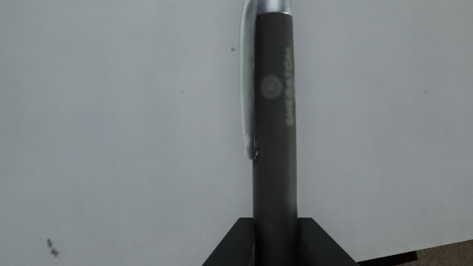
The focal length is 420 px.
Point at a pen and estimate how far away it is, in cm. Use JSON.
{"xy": [274, 98], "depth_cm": 10.4}
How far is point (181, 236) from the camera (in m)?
0.165
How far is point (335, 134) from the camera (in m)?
0.164
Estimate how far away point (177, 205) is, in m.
0.164
